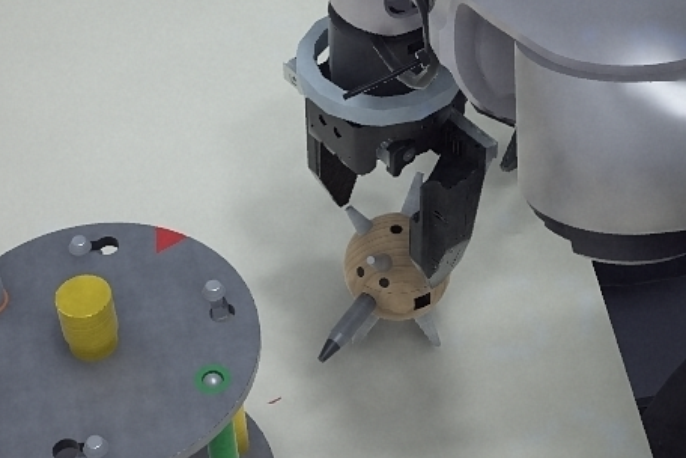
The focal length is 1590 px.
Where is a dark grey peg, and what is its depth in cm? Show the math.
Location: (367, 305)
Opposite edges: (319, 361), (371, 296)
Size in the image = sqrt((371 - 319)^2 + (361 - 296)^2) = 83 px
True size ≈ 4.1 cm
Depth = focal length * true size / size in the image = 1590 * 4.1 / 83 = 78.5 cm
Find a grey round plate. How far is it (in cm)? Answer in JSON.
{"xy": [140, 386], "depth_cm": 62.1}
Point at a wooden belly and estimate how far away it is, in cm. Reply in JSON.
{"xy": [408, 302], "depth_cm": 74.8}
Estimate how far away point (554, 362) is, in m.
0.763
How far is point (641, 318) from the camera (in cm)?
176.3
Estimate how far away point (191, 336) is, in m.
0.637
